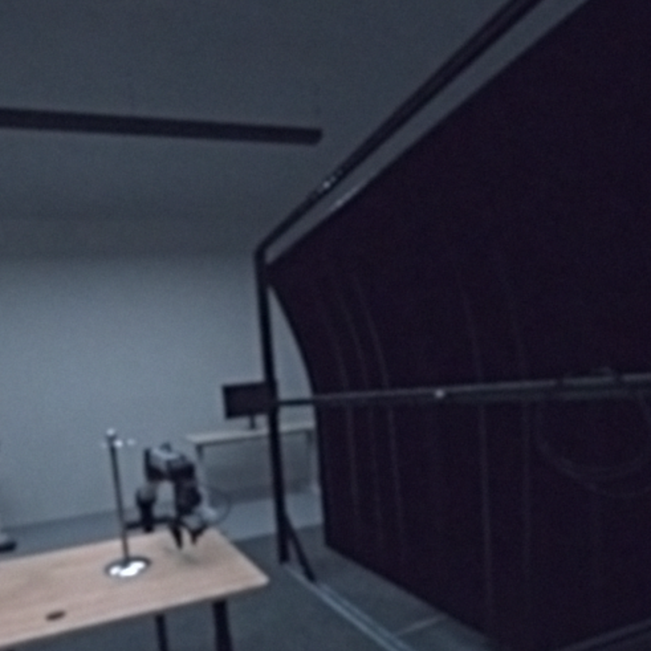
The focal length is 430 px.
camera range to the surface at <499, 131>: 1.57 meters
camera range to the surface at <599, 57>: 1.36 meters
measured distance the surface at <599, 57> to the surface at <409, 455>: 1.39 meters
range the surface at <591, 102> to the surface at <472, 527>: 1.35 meters
